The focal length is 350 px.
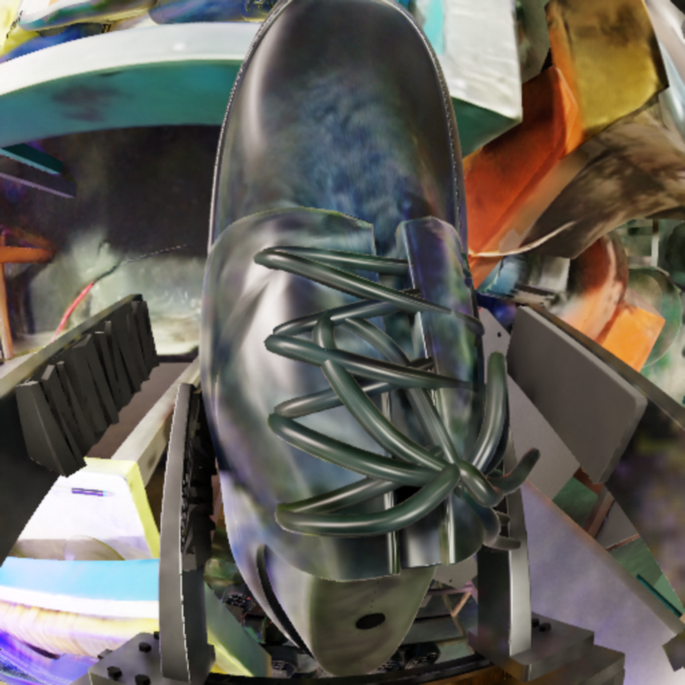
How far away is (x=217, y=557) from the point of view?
0.884m

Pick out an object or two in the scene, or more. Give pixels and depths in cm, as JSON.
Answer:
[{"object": "black shoe", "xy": [304, 238], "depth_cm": 6.3}]

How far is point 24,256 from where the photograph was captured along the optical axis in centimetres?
64.8

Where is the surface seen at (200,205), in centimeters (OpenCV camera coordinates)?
(-39.3, -37.9, 85.2)

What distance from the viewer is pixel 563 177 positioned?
35.5 centimetres

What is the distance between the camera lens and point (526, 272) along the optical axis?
2.068 ft

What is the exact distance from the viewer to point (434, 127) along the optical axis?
102 mm

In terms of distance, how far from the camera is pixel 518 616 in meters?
0.065

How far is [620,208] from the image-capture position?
0.408 meters

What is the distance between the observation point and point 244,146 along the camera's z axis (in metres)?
0.085

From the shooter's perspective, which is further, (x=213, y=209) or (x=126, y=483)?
(x=126, y=483)

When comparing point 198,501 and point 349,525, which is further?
point 198,501

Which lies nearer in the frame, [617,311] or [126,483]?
[126,483]

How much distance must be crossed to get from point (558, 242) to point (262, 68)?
1.875 ft

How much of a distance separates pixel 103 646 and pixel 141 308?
0.929ft

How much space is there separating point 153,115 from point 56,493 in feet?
1.530

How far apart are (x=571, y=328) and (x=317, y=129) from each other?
3.18 inches

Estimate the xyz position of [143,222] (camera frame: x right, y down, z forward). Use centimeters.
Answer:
(-56.5, -34.0, 83.5)
